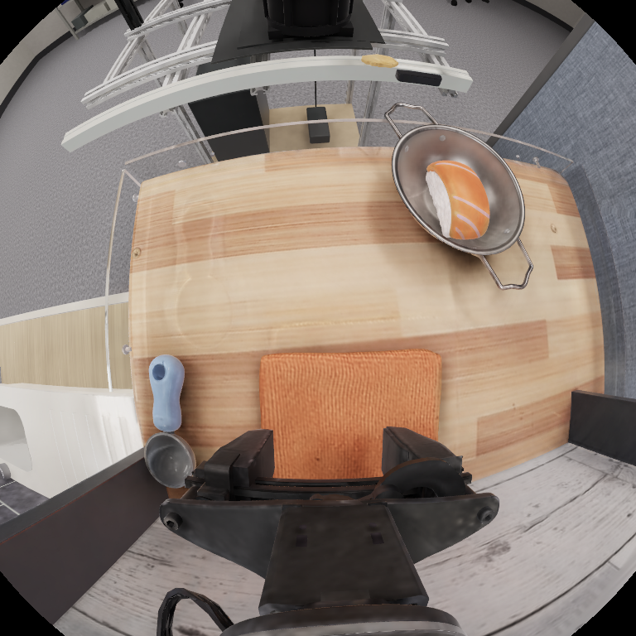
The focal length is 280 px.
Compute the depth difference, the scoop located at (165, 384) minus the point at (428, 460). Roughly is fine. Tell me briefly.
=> Roughly 7 cm.
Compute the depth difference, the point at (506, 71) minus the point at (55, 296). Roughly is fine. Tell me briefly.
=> Roughly 12 cm.
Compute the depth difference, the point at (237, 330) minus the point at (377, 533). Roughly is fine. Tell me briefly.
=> Roughly 12 cm.
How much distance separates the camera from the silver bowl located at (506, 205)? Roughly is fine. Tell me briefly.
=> Looks like 15 cm.
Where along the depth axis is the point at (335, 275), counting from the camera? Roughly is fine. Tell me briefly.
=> That's 17 cm.
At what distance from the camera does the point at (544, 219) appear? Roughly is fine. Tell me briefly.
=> 17 cm from the camera.
